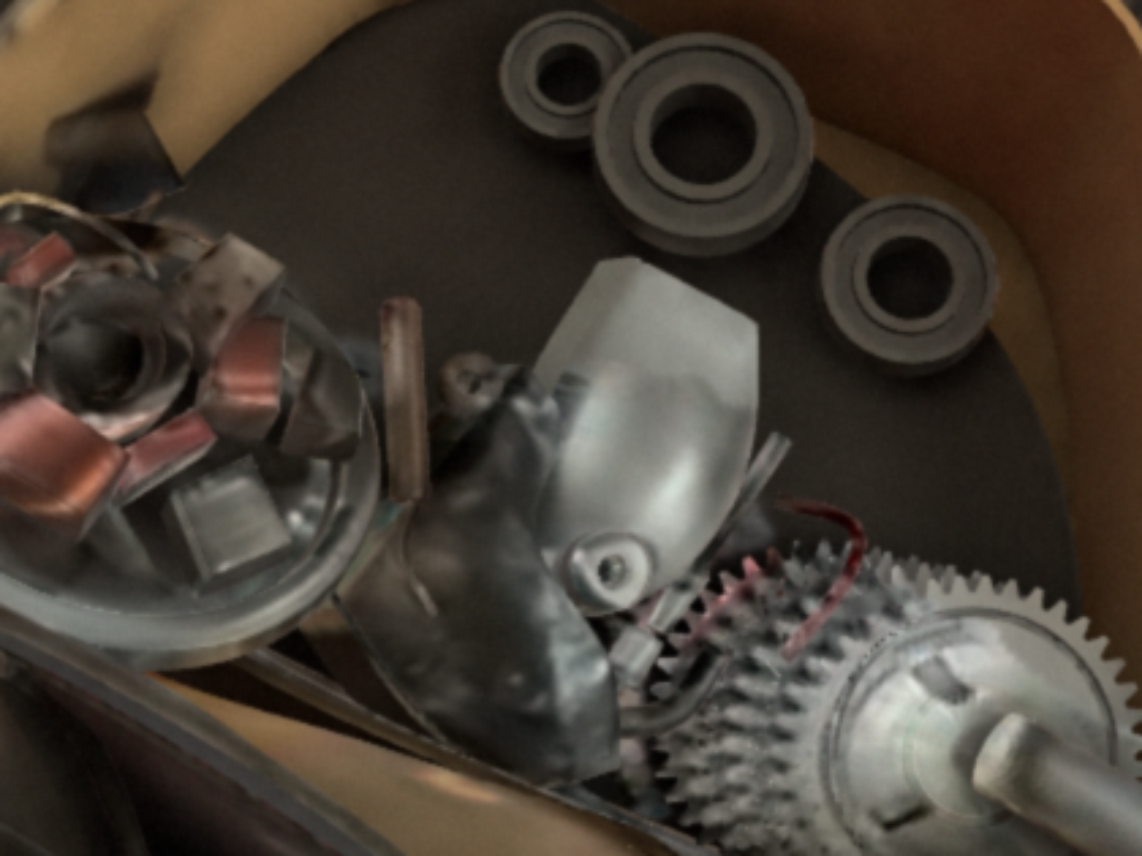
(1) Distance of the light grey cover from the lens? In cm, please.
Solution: About 54.6 centimeters
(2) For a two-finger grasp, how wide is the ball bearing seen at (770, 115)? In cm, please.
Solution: About 5.5 centimeters
